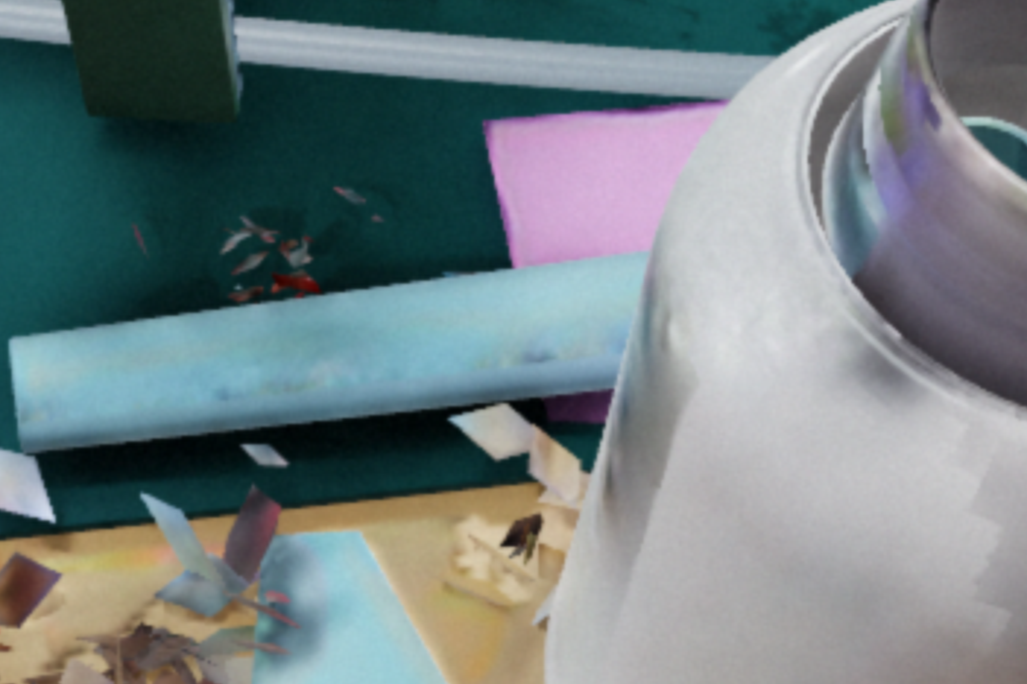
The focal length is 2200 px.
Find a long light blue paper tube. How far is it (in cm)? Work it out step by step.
Location: (454, 320)
Endpoints: (327, 295), (343, 417)
Apparent size = √((343 - 327)² + (417 - 295)²) = 123 px
Actual size ≈ 1.7 cm
Depth = focal length × actual size / apparent size = 2200 × 1.7 / 123 = 30.4 cm
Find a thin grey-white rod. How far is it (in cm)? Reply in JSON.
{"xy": [592, 68], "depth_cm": 35.5}
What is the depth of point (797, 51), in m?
0.226
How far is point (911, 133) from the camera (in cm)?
19.6
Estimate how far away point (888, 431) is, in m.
0.196
